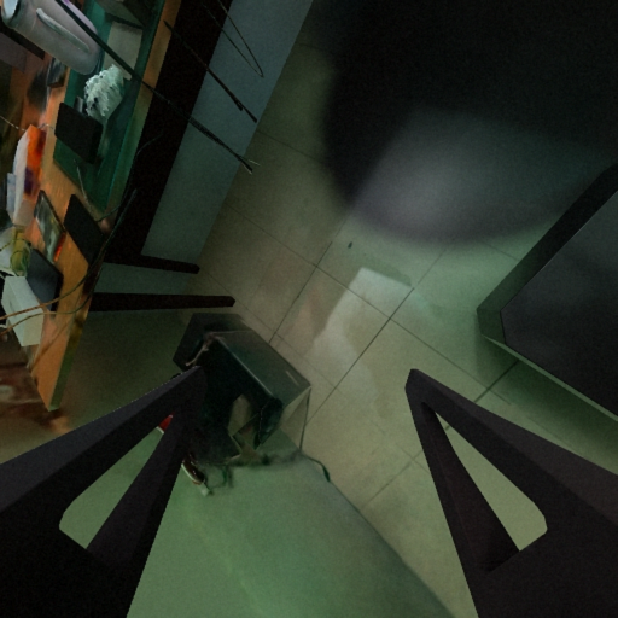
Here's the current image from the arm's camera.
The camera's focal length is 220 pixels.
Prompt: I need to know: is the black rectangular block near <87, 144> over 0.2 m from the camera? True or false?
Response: True

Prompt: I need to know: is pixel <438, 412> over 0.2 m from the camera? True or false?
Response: False

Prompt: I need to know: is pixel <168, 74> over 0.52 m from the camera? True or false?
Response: True

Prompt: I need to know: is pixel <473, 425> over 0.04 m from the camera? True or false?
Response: True

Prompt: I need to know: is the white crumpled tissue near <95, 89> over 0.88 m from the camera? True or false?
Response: False

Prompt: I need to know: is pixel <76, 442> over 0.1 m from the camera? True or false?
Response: False

